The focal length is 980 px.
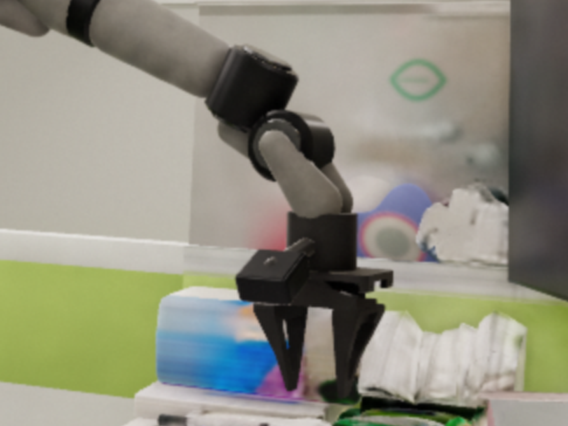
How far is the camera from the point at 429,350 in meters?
0.946

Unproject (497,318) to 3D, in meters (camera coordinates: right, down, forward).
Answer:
(0.203, 0.101, 0.955)

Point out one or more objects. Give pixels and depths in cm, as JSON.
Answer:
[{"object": "white tissues", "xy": [392, 350], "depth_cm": 91.8}]

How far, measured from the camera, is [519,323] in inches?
38.32

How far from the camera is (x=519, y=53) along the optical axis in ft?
3.102

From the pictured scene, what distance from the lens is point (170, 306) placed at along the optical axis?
3.192 feet

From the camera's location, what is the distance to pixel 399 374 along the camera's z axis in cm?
90.4

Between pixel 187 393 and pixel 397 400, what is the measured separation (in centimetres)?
20.2

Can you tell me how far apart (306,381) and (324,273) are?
0.222 metres

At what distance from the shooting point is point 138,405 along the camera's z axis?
3.094 ft

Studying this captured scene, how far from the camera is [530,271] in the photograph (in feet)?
3.041

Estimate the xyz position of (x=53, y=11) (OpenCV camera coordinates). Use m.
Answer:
(-0.199, -0.175, 0.829)

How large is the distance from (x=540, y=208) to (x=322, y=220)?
24.7 centimetres

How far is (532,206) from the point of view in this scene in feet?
3.022
